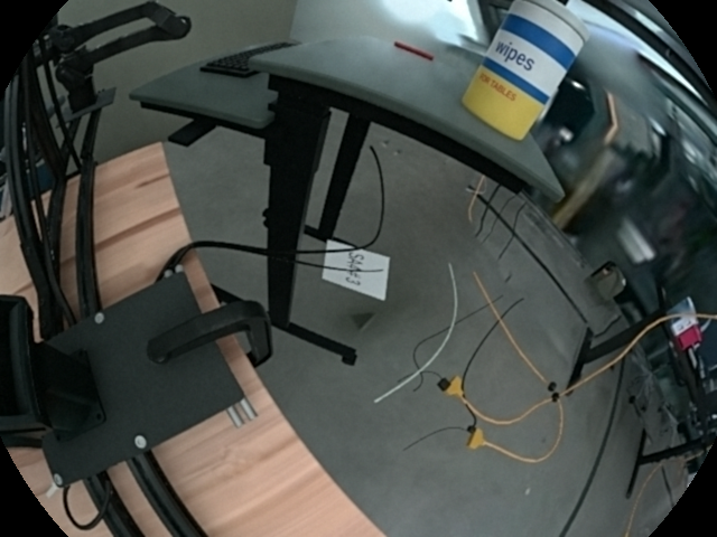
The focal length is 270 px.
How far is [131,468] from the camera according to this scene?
110 mm

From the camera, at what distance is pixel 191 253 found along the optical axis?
244 millimetres

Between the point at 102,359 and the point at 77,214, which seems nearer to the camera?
the point at 102,359

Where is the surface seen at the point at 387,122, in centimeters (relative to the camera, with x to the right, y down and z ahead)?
(3.7, -19.0, 31.8)

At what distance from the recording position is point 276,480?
158 millimetres

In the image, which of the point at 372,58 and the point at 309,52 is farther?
the point at 372,58

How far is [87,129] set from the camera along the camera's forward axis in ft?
0.90

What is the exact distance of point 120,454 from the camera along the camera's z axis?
0.357 feet

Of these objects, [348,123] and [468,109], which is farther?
[348,123]

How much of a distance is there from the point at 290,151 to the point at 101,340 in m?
0.37

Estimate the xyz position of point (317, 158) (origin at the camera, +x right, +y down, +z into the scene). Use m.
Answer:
(-0.067, -0.182, 0.421)

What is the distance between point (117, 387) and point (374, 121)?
39.6 centimetres

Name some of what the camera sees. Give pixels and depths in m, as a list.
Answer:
- dark grey furniture (390,94): 0.269 m
- wipes canister (511,90): 0.271 m

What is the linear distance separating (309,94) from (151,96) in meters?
0.32

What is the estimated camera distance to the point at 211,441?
16.1 cm

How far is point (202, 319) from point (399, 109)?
0.939ft

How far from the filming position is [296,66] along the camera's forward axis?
26.1 cm

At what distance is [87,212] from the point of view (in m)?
0.20
